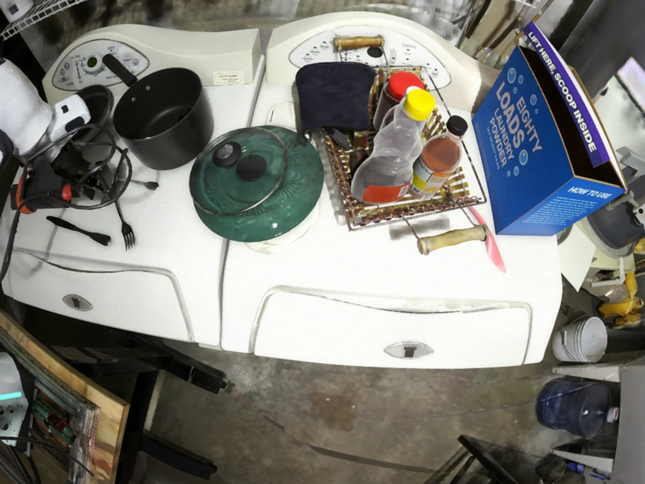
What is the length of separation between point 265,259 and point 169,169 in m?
0.27

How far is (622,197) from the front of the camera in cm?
82.6

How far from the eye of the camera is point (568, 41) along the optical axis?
558 millimetres

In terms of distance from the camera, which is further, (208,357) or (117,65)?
(208,357)

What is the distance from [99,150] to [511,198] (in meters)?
0.87

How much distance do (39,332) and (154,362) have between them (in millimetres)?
1032

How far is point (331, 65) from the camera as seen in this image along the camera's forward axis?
51.7 centimetres

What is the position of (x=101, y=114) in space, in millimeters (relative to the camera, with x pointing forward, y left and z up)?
(605, 561, 323)

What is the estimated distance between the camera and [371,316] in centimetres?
51.7

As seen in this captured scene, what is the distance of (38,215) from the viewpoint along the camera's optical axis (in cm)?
51.7

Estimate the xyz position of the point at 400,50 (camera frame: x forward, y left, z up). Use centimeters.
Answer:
(55.2, -16.2, 39.8)

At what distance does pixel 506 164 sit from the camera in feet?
1.62

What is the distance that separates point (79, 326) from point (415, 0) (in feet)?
6.74

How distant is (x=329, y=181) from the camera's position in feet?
1.83

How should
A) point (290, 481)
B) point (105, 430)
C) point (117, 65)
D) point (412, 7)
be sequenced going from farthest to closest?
point (290, 481)
point (412, 7)
point (117, 65)
point (105, 430)

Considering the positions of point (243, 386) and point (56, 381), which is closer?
point (56, 381)

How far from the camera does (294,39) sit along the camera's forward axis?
549 millimetres
